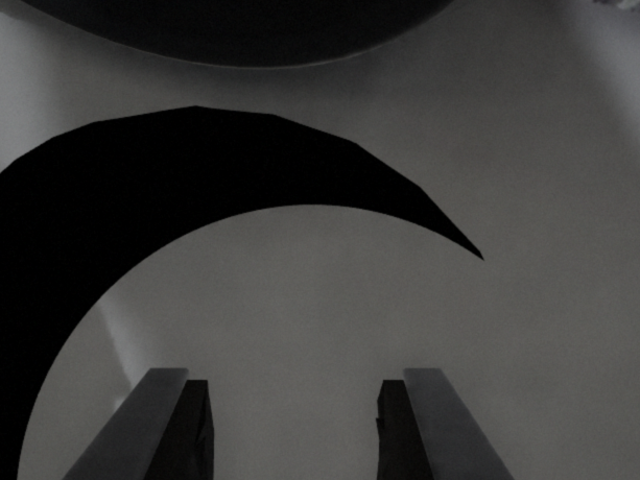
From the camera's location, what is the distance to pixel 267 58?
15.5 centimetres

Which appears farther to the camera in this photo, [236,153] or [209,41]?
[209,41]

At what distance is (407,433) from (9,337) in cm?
6.3

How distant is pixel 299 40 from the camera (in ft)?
0.492

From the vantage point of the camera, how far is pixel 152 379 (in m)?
0.089

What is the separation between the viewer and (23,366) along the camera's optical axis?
0.017 metres

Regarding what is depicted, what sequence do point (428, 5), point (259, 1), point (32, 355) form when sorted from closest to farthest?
point (32, 355)
point (428, 5)
point (259, 1)

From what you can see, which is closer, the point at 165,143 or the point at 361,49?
the point at 165,143

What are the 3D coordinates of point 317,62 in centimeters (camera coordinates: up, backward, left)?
(2.9, -15.3, 0.0)

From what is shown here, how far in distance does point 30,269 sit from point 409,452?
2.32 inches

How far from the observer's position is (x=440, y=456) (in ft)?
0.230

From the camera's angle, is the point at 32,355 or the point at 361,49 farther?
the point at 361,49

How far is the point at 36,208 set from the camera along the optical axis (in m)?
0.018

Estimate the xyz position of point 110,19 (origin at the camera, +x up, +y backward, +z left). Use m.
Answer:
(0.038, -0.161, 0.036)

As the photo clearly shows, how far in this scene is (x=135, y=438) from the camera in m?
0.074

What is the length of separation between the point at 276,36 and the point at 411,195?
5.44 inches

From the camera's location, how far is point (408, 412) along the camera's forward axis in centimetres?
8.2

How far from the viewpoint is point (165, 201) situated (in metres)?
0.018

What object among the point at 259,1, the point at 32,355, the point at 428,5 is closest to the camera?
the point at 32,355

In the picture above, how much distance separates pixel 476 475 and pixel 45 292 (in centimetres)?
5.4

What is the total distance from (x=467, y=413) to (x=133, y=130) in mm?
66

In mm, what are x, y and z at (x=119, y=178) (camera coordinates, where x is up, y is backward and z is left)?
(1, -18, 4)

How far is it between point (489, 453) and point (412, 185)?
0.057 m
